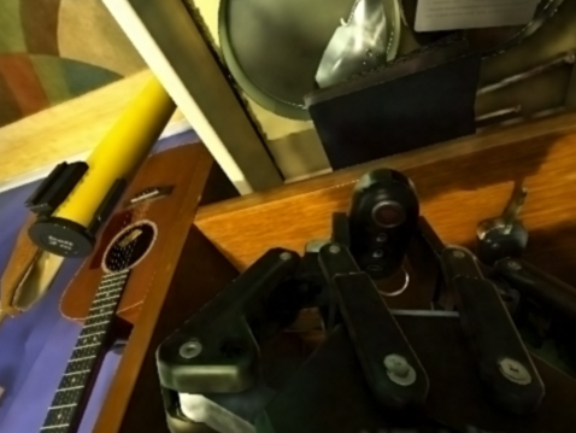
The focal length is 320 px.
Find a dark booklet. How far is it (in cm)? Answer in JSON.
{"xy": [412, 112], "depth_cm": 25.0}
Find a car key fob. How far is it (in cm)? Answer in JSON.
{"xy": [393, 221], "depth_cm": 14.4}
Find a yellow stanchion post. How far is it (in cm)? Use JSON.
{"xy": [72, 218], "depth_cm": 36.9}
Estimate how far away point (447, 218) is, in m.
0.229
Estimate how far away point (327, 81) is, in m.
0.266
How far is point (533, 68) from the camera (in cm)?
26.9
